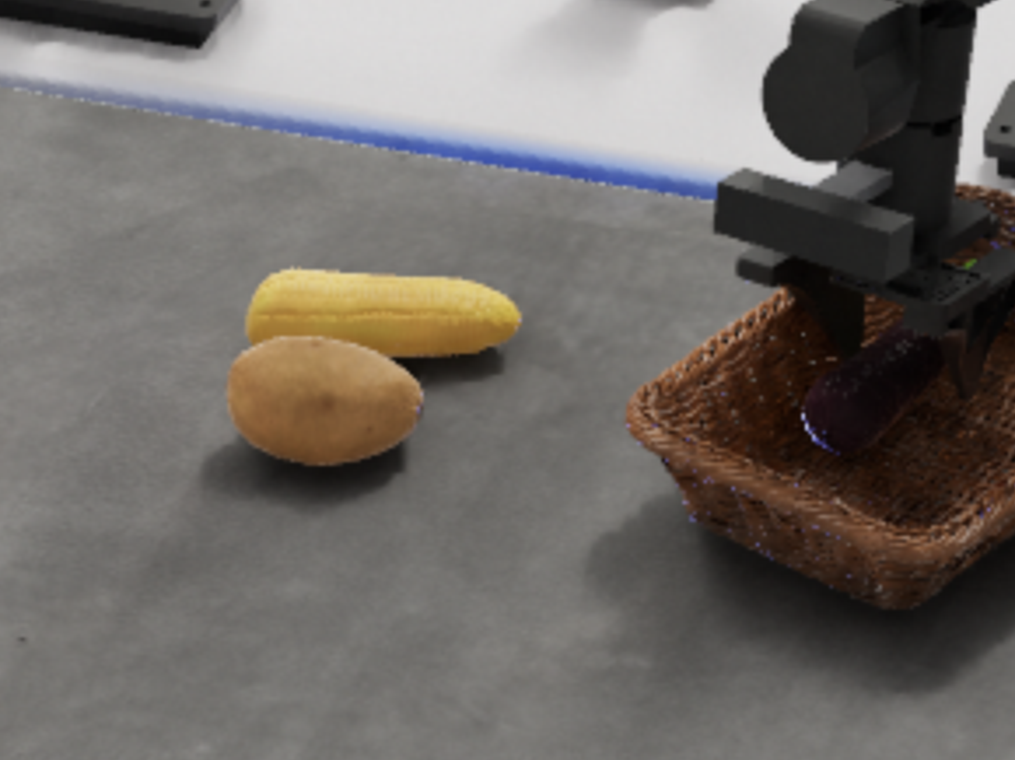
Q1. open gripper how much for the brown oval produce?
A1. About 0.06 meters, judging by the image.

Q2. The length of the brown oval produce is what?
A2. around 0.09 meters

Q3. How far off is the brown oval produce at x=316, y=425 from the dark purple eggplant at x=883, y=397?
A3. They're about 0.27 meters apart.

